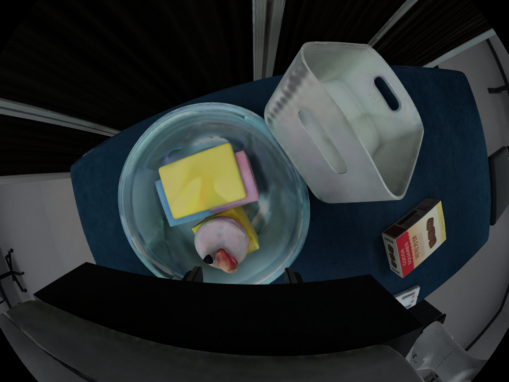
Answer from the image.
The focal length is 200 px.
(1) From the wrist camera's point of view, how high or low is the yellow block @ (202,177) relative to the gripper's aim?
Options: up 3.8 in | down 3.8 in
Solution: up 3.8 in
(2) Report fingertip-to-snack box @ (413,236) range.
Options: 7.1 in | 12.8 in | 23.1 in | 3.9 in
Solution: 12.8 in
(3) What two moves in the plane normal to the approach direction would put the TCP in line with the white plastic bin @ (311,119)?
Options: right 3.5 in, up 7.0 in | left 3.5 in, down 7.0 in | right 3.5 in, down 7.0 in | left 3.5 in, up 7.0 in
Solution: right 3.5 in, up 7.0 in
